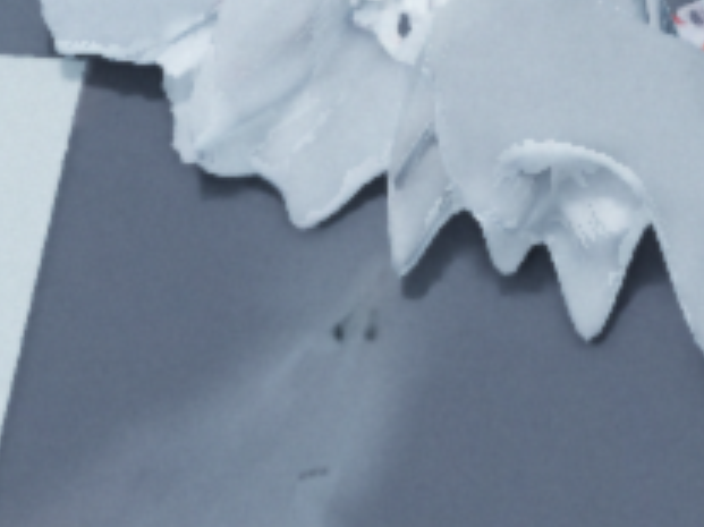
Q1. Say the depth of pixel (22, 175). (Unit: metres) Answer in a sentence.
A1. It's about 2.94 metres away.

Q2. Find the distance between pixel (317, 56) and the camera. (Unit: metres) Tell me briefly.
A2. 2.80 metres from the camera.

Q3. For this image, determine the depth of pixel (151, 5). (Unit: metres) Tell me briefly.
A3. Roughly 2.89 metres from the viewpoint.

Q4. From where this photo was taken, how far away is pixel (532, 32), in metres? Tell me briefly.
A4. Roughly 2.68 metres from the viewpoint.

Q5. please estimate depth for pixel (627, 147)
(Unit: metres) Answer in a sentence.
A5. It's roughly 2.63 metres from the lens.

